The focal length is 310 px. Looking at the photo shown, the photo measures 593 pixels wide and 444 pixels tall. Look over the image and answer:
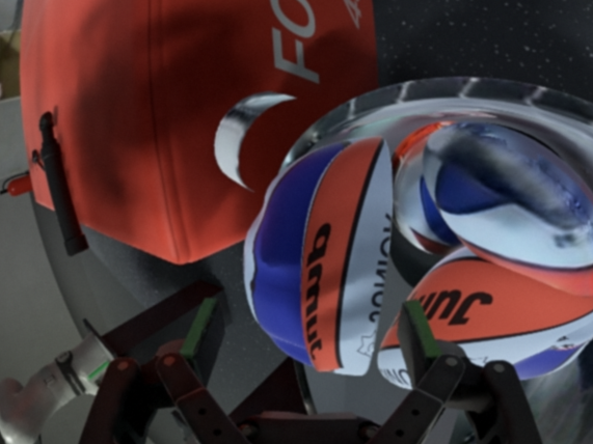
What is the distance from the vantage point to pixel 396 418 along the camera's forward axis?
73 millimetres

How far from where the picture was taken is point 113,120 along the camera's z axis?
224mm

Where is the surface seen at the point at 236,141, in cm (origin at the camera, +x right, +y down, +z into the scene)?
(-3.3, -4.3, 16.1)

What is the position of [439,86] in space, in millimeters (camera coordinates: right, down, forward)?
(69, -67, 129)

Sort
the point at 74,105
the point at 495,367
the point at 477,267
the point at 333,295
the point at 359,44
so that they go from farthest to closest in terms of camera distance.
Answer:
1. the point at 359,44
2. the point at 74,105
3. the point at 477,267
4. the point at 333,295
5. the point at 495,367

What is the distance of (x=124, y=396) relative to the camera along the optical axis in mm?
84

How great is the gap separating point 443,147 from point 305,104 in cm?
17.7

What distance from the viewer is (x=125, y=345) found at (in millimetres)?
701

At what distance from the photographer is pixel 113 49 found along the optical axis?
0.198 m

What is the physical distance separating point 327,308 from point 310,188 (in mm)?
60

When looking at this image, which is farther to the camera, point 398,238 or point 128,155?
point 398,238

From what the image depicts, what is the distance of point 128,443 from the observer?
0.081m

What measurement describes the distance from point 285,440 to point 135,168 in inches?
8.52

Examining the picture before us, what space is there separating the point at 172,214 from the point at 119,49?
0.142 meters

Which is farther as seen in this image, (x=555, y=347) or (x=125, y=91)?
(x=125, y=91)

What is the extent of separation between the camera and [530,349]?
156mm

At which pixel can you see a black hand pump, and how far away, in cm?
(61, 187), 34.8 cm

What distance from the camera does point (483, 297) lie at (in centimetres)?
17.9
